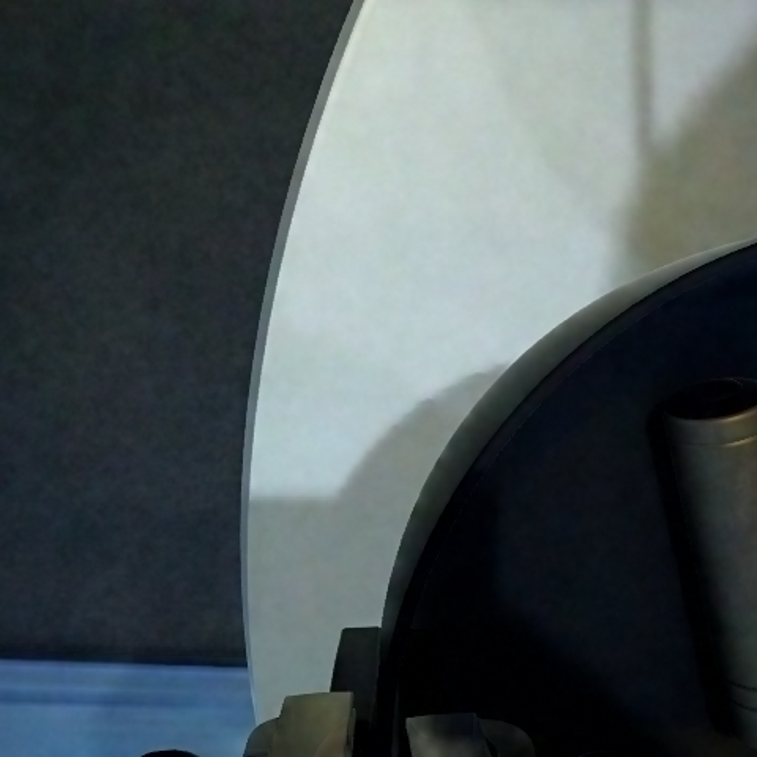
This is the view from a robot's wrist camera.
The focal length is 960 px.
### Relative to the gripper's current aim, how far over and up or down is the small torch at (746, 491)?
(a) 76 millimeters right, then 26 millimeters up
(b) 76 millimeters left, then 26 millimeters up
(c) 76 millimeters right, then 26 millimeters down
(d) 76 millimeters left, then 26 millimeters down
(a)

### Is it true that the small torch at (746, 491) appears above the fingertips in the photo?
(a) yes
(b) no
(a)

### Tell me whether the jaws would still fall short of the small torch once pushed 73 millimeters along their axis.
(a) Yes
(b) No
(b)

